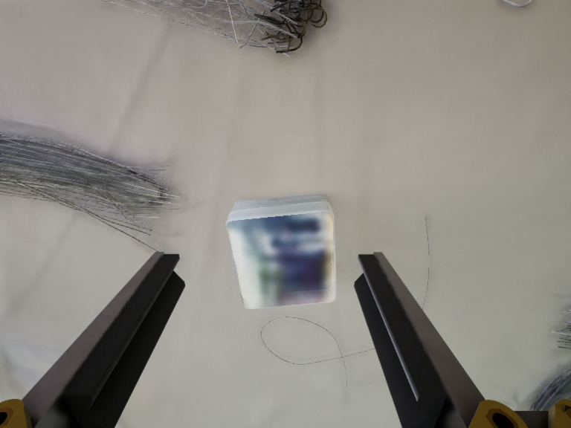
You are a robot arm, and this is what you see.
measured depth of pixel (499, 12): 14.6 cm
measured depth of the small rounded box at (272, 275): 18.5 cm
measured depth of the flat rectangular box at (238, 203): 18.5 cm
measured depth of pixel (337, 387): 28.4 cm
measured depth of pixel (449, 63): 15.6 cm
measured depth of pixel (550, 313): 23.7 cm
